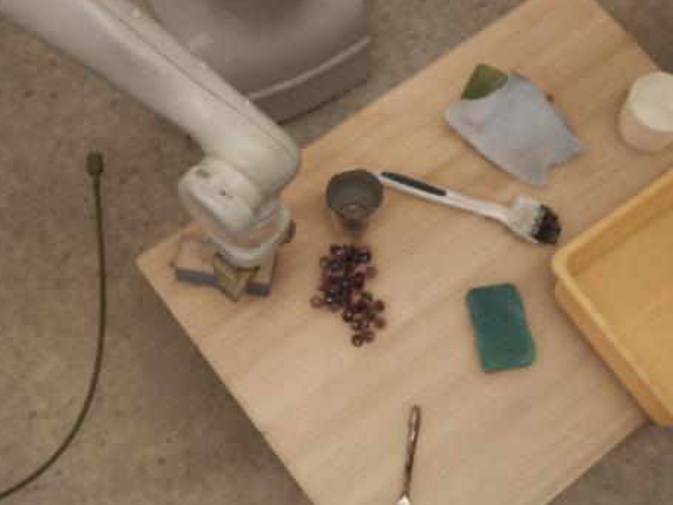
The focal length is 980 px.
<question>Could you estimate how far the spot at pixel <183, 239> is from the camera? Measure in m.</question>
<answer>1.32 metres</answer>
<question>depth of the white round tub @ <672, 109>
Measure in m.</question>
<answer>1.42 metres</answer>
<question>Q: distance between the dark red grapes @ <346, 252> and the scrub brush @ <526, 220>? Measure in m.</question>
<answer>0.25 metres</answer>
